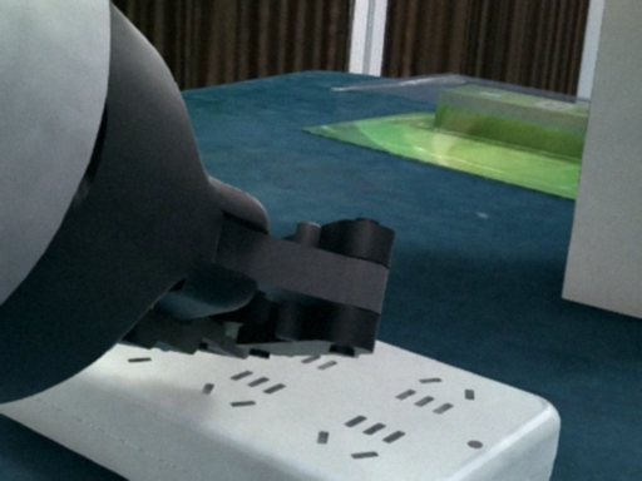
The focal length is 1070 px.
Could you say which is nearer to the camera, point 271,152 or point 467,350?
point 467,350

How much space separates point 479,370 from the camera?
414mm

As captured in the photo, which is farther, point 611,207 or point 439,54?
point 439,54

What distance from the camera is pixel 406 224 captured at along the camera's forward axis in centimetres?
61.1

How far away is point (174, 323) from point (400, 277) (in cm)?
30.2

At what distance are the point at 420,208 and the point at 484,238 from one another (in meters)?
0.07

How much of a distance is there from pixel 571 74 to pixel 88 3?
159.1 cm

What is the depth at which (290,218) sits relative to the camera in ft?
1.99

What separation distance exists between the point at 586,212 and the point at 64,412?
0.882 ft

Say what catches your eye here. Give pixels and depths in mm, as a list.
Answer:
- green plastic blister package (470, 112): 763 mm

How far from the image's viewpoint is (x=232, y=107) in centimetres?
95.0

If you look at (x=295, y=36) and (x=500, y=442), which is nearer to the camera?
(x=500, y=442)

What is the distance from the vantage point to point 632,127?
473 mm

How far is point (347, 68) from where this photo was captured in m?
1.38

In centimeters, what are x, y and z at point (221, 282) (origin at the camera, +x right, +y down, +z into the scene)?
(-1.7, 0.7, 18.7)

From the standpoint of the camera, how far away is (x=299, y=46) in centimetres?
133.9

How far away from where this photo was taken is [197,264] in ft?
0.59

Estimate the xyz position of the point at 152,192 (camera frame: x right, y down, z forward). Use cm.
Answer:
(-2.5, -0.7, 16.0)
